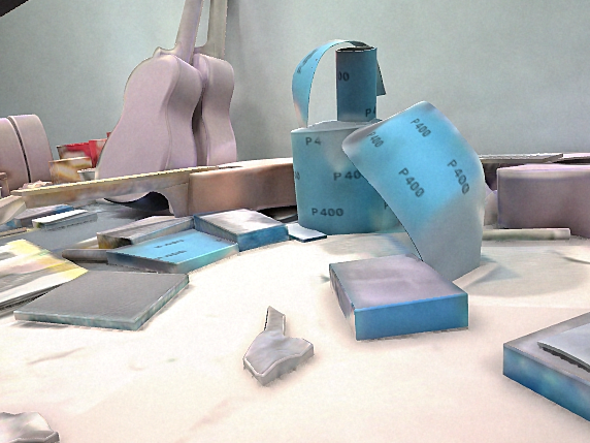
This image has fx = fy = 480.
**camera to the pale purple ukulele @ (149, 120) distance pls
Report lengths in m.**
0.829 meters

**Is the blue sandpaper roll @ (423, 147) further back in the scene than the spot at pixel (581, 14)?**
no

**Report the depth value at the sanding block @ (412, 291). Report lengths in m.**
0.333 meters

**What's the distance from my viewpoint to the spot at pixel (135, 345), in m?**
0.343 meters

